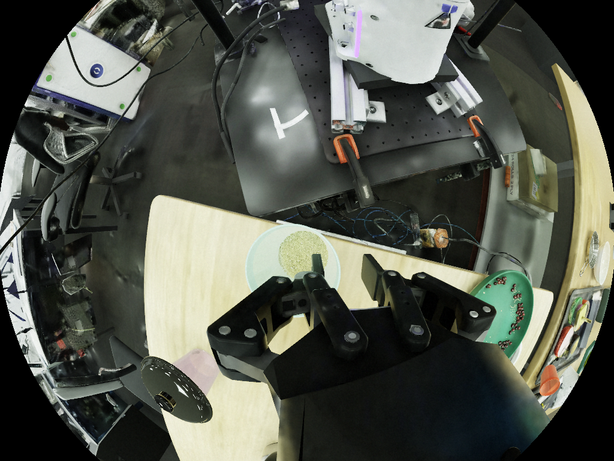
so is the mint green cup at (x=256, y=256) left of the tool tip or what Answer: yes
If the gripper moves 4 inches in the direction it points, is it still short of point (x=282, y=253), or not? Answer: no
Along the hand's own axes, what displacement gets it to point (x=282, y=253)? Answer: left: 2.2 inches, down: 0.6 inches, forward: 2.8 inches
